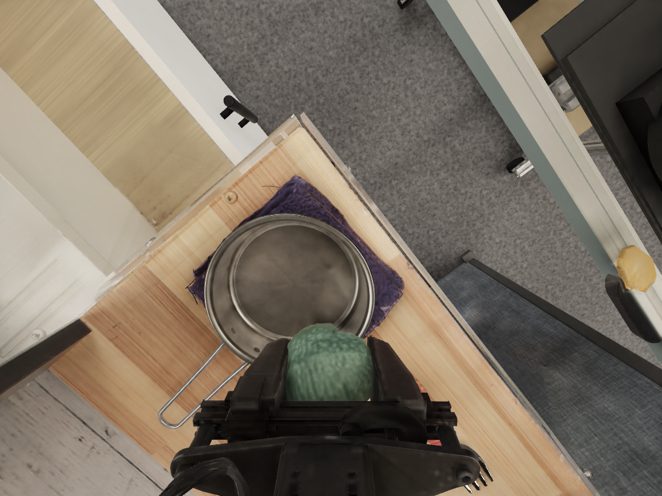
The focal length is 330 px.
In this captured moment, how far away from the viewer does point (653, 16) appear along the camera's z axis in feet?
0.61

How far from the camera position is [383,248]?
22.3 cm

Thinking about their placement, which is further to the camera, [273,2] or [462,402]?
[273,2]

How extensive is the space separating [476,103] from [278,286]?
0.75 meters

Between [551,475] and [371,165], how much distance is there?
25.80 inches

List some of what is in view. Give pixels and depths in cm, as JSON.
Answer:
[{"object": "silver vessel", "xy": [274, 253], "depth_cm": 21.4}]

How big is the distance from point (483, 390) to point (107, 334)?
0.914 feet

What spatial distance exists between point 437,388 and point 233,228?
19.0cm

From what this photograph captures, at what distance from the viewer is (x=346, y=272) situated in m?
0.22

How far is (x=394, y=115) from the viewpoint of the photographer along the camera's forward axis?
76.9cm

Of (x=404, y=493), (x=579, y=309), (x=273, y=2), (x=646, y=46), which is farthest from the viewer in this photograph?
(x=579, y=309)

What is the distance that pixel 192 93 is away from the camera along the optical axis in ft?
1.05

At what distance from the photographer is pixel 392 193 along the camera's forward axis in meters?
0.81

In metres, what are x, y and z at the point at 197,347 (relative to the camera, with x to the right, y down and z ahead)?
(-0.096, 0.072, 0.238)

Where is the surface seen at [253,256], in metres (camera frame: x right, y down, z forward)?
(-0.051, 0.006, 0.214)

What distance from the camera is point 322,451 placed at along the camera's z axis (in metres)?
0.10

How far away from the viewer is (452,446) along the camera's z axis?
11.5 centimetres
